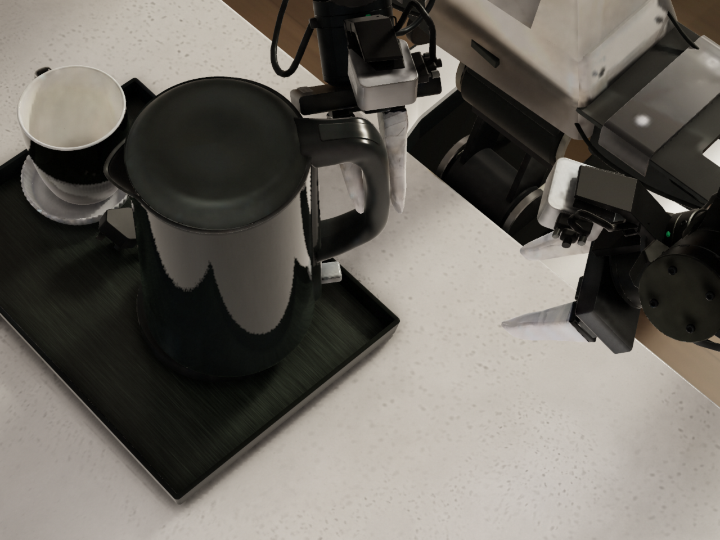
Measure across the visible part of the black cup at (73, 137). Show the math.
True size ≈ 11.9 cm
Opposite edges: (73, 65), (73, 203)
Size in the image = 203 - 65 = 138 px
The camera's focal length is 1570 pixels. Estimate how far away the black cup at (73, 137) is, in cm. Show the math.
Distance from the camera = focal length * true size / size in the image = 1570 * 11.9 / 138 = 135.4 cm
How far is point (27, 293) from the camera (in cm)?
133.2
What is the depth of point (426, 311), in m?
1.333
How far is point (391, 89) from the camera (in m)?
1.077
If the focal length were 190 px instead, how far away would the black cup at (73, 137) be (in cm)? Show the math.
Distance from the camera = focal length * true size / size in the image = 190 * 11.9 / 138 = 16.4 cm
